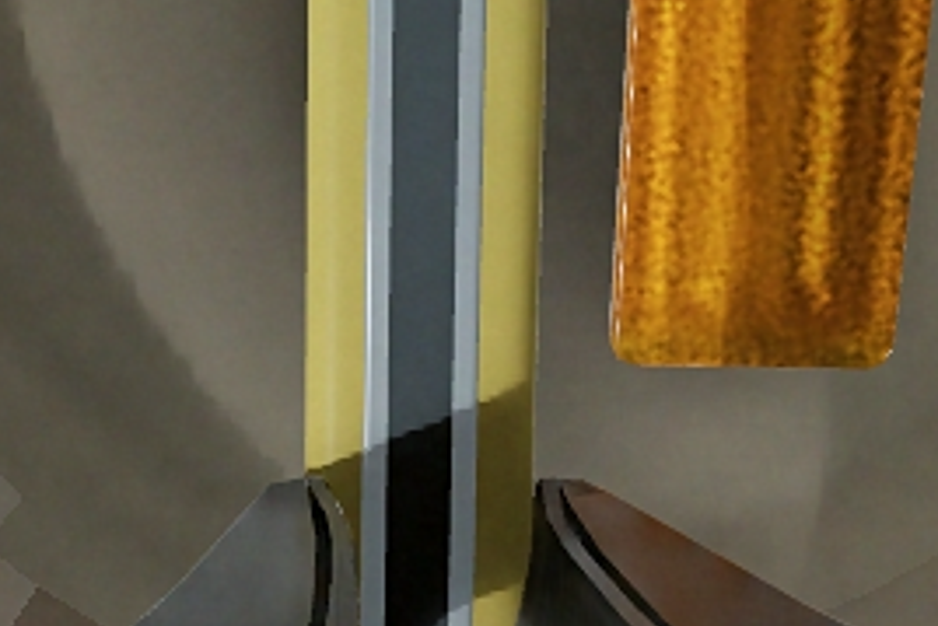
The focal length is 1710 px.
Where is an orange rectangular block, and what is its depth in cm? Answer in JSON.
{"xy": [747, 204], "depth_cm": 14.3}
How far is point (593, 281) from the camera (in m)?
0.159
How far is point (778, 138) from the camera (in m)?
0.141
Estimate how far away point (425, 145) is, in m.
0.092
